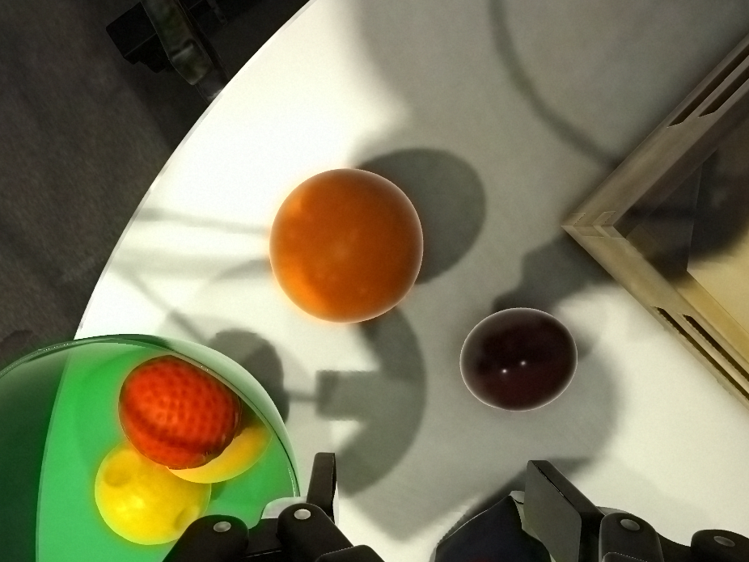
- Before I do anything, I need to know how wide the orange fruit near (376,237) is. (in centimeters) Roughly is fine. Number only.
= 7
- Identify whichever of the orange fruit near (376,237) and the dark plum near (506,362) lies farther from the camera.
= dark plum
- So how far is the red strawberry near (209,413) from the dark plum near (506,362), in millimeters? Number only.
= 135
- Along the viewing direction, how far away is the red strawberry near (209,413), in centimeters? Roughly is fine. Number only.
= 18
